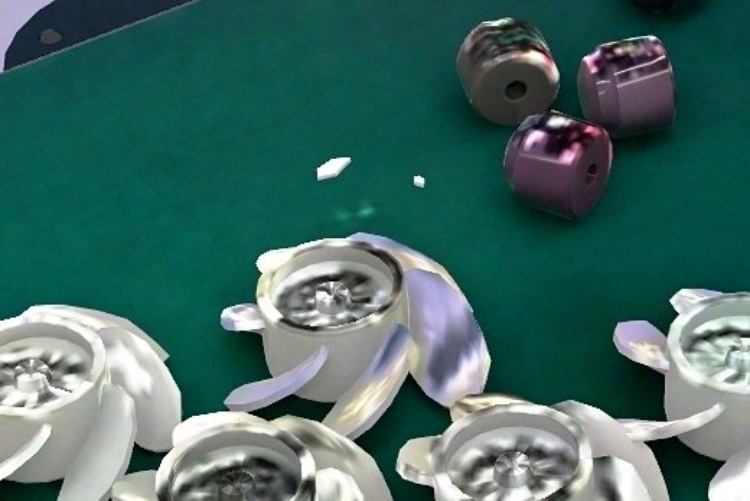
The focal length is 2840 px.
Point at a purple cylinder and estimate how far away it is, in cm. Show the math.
Position in the image: (560, 178)
Opposite edges: (541, 210), (572, 117)
Apparent size = sqrt((572 - 541)^2 + (210 - 117)^2) = 98 px
Physical size ≈ 1.9 cm
Distance = focal length * physical size / apparent size = 2840 * 1.9 / 98 = 55.1 cm
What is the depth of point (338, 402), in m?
0.520
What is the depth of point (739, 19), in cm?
60.2
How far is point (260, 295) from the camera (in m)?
0.521
